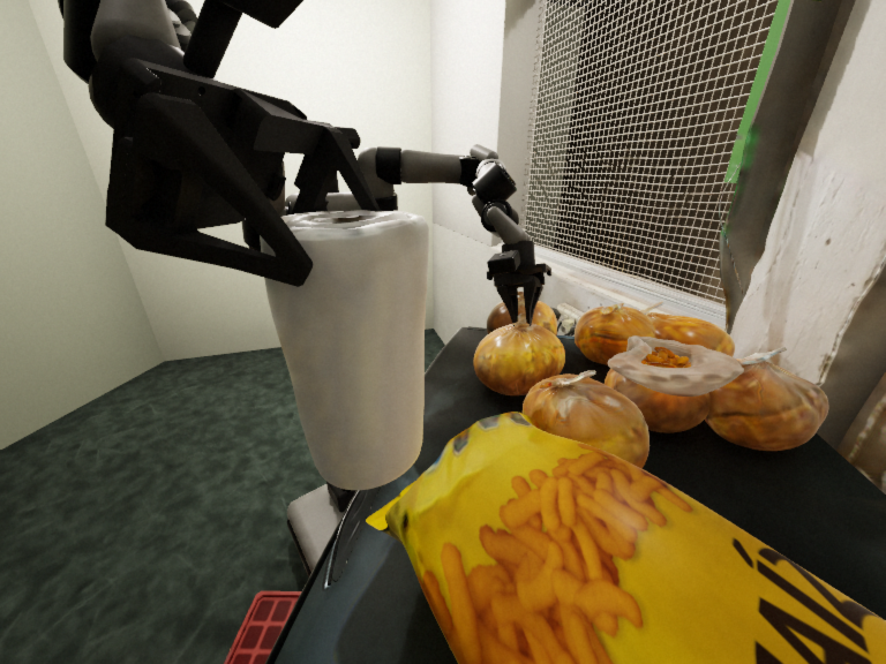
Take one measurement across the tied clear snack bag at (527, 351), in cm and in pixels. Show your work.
Actual span: about 15.3 cm
Endpoints: (482, 381), (554, 334)
Span in pixels = sqrt((554 - 482)^2 + (381 - 334)^2) = 86 px
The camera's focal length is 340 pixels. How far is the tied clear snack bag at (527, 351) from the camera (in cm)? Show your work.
Distance from the camera = focal length * actual span / span in pixels = 340 * 15.3 / 86 = 60.5 cm
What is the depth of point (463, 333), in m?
0.857
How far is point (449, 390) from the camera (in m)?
0.629
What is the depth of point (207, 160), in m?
0.133
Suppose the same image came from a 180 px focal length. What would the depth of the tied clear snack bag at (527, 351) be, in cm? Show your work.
Distance from the camera = focal length * actual span / span in pixels = 180 * 15.3 / 86 = 32.0 cm
